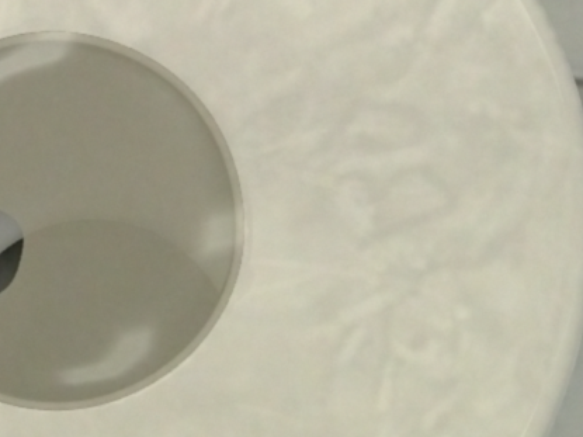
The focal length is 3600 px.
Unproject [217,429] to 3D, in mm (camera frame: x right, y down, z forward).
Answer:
(-8, 21, 365)

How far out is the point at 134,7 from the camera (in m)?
0.37

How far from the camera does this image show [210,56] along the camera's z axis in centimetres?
37.3

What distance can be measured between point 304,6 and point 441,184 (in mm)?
24

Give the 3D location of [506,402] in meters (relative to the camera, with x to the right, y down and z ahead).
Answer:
(0.022, 0.019, 0.367)

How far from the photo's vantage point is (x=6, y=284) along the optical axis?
0.47 meters

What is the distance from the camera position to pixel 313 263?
369 millimetres

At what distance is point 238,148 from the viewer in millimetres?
372

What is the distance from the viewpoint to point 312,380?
36.6 centimetres

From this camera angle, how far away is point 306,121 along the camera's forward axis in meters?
0.37

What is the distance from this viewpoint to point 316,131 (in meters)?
0.37

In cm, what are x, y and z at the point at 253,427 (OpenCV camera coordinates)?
(-0.4, 2.1, 36.5)

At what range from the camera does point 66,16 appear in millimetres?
374
